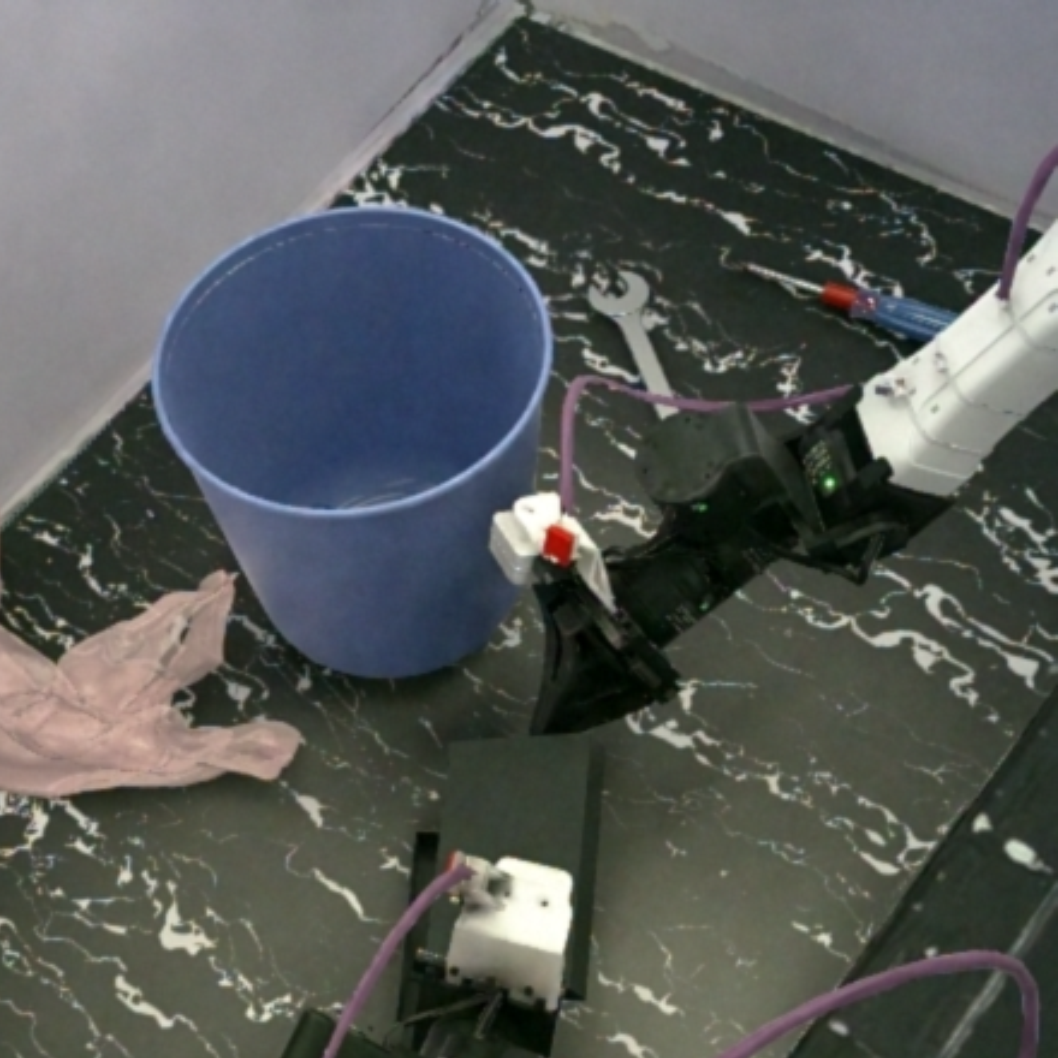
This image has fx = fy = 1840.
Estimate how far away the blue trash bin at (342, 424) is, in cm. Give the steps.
Real size ≈ 30.7 cm
Edges: (313, 660), (372, 207)
Size in pixels = √((372 - 313)² + (660 - 207)²) = 457 px
Depth = focal length × real size / size in pixels = 1840 × 30.7 / 457 = 123.6 cm
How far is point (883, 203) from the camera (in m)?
1.479
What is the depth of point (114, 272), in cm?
145.0
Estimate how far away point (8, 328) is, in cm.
138.1
